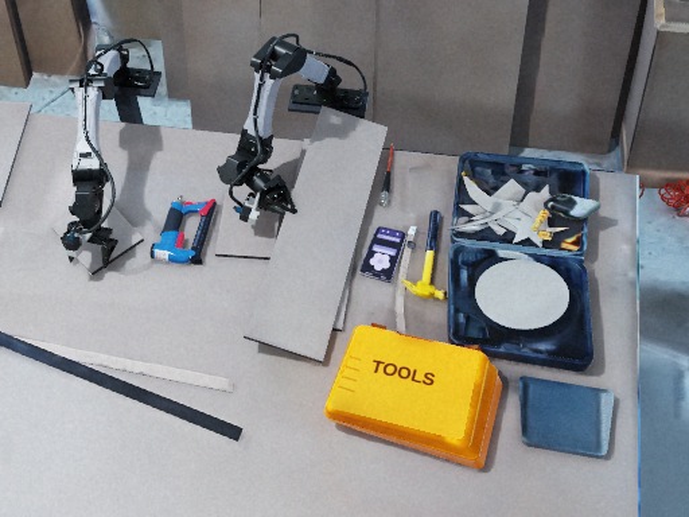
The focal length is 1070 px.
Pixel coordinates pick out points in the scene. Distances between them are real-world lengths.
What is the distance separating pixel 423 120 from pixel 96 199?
1608 millimetres

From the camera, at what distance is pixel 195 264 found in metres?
2.812

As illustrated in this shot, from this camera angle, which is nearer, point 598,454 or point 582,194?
point 598,454

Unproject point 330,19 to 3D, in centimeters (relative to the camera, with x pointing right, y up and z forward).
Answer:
(-4.9, 83.1, 373.6)

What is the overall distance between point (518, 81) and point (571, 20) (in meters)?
0.298

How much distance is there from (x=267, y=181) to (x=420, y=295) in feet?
1.649

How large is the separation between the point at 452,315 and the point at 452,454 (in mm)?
371

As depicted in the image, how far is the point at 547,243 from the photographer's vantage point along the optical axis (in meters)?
2.787

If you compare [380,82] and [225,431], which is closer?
[225,431]

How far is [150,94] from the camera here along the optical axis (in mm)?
3132

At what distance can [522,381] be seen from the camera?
8.467ft

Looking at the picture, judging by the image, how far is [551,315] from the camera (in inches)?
103.51

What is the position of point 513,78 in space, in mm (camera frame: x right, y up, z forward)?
(595, 633, 3781)

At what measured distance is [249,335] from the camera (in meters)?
2.611

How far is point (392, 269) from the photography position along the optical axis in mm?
2785

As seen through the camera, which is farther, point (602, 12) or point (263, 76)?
point (602, 12)

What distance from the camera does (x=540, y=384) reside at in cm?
257.6
